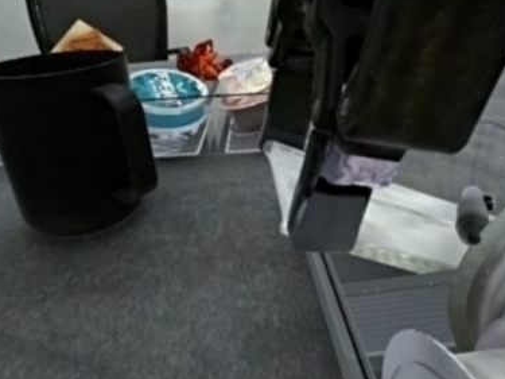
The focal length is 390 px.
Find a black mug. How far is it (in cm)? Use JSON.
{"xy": [61, 124], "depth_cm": 20.7}
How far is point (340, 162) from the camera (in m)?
0.099
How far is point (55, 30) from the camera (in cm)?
131.7
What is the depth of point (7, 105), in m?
0.200
